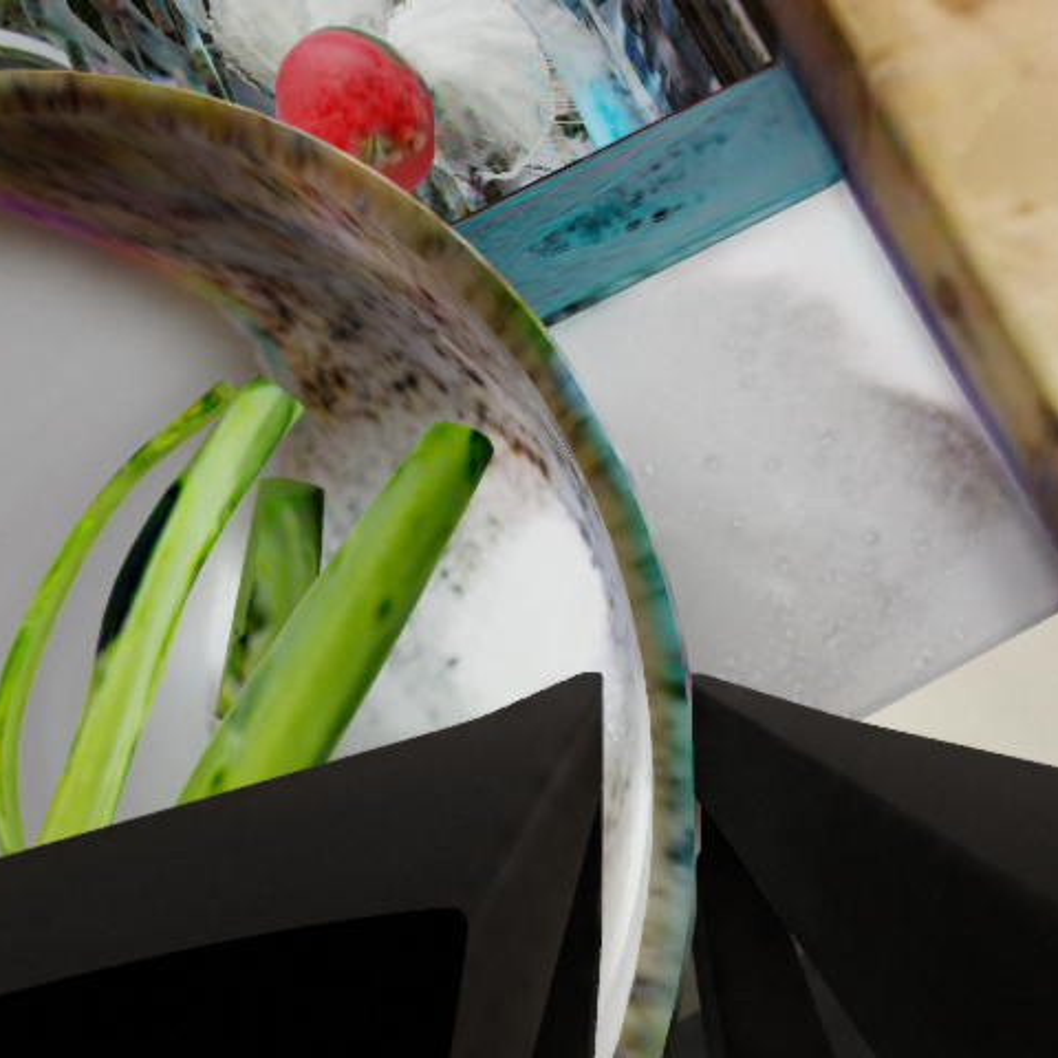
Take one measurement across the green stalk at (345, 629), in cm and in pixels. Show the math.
Physical size ~ 1.5 cm
Edges: (301, 601), (387, 656)
Size in the image = sqrt((387 - 301)**2 + (656 - 601)**2) = 102 px
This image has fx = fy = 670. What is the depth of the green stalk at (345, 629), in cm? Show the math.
Depth = focal length * physical size / size in the image = 670 * 1.5 / 102 = 9.9 cm
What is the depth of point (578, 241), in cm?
15.4
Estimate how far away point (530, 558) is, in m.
0.13
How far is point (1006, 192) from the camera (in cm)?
12.5
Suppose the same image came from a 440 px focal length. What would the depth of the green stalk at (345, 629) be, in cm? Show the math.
Depth = focal length * physical size / size in the image = 440 * 1.5 / 102 = 6.5 cm
